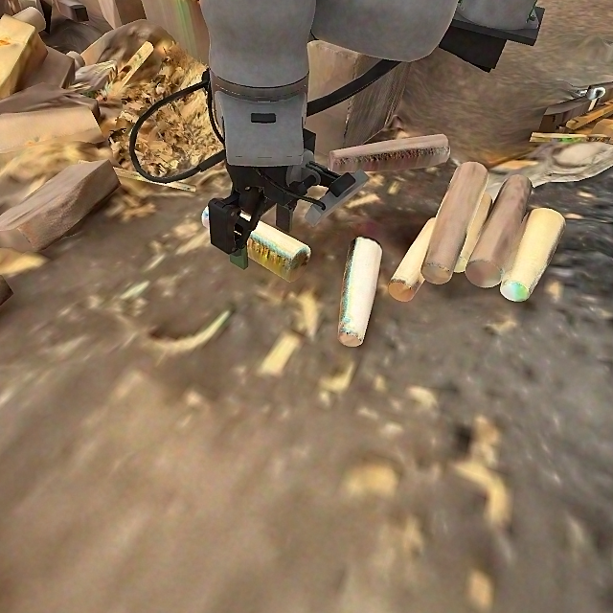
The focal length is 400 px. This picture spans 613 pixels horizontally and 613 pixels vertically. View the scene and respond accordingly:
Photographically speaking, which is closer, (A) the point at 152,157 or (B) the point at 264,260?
(B) the point at 264,260

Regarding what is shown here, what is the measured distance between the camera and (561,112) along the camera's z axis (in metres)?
0.71

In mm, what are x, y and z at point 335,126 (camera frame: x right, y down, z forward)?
(46, -285, 635)

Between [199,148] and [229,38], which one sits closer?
[229,38]

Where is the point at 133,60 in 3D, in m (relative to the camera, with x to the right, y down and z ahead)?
(-0.289, -0.411, 0.668)

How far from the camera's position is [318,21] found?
1.130 feet

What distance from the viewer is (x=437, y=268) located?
0.46 meters

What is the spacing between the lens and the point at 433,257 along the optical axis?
466 mm

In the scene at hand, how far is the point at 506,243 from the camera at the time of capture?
48.8 cm

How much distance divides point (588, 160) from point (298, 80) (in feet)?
1.91

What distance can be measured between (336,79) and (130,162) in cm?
32.4

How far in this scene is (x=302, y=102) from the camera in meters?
0.34

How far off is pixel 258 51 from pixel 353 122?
0.37 m

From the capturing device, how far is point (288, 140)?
32.6 centimetres

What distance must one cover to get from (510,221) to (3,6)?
1013mm

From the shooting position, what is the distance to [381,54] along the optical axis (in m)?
0.35

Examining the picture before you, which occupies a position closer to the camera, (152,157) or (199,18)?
(152,157)
